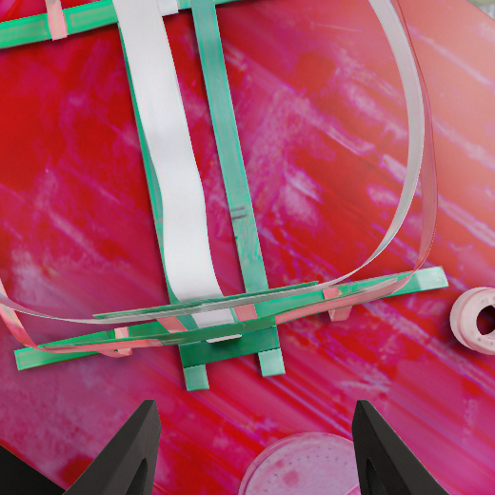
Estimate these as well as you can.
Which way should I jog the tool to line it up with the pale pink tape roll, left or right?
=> right
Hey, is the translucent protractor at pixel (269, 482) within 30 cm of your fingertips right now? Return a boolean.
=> true
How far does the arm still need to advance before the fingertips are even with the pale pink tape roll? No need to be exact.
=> approximately 10 cm
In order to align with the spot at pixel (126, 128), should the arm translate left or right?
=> left
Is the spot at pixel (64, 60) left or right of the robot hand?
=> left
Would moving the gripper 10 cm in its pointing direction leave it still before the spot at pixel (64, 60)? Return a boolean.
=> true
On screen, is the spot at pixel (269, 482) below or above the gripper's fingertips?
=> below
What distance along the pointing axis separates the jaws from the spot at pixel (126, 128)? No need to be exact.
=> approximately 19 cm
